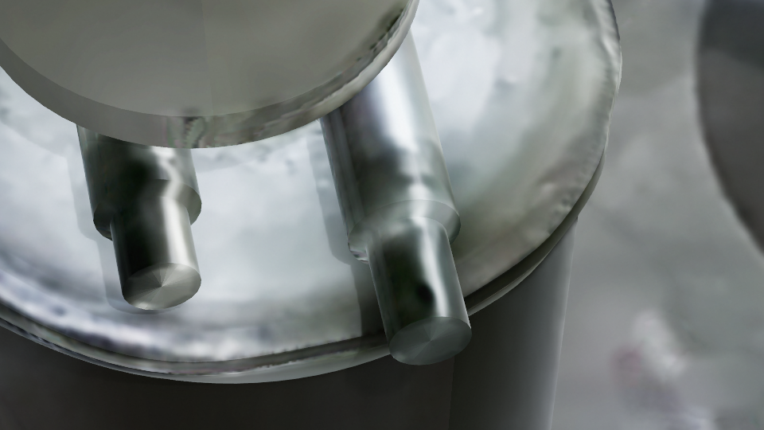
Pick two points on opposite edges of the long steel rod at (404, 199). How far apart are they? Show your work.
Physical span: about 2.4 cm
Opposite edges: (341, 216), (451, 188)
Span in pixels = sqrt((451 - 341)^2 + (216 - 188)^2) = 114 px
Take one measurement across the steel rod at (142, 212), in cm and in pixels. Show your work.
Physical span: about 2.3 cm
Opposite edges: (93, 221), (201, 202)
Span in pixels = sqrt((201 - 93)^2 + (221 - 202)^2) = 110 px
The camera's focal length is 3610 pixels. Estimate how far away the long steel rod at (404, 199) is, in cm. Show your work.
Distance from the camera = focal length * physical span / span in pixels = 3610 * 2.4 / 114 = 76.0 cm
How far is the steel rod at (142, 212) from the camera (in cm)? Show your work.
Distance from the camera = focal length * physical span / span in pixels = 3610 * 2.3 / 110 = 75.5 cm
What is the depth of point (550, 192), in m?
0.773
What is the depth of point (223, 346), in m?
0.749
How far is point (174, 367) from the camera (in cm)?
75.0
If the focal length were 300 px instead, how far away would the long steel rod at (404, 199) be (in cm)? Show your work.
Distance from the camera = focal length * physical span / span in pixels = 300 * 2.4 / 114 = 6.3 cm
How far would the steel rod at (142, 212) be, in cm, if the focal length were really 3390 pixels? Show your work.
Distance from the camera = focal length * physical span / span in pixels = 3390 * 2.3 / 110 = 70.9 cm
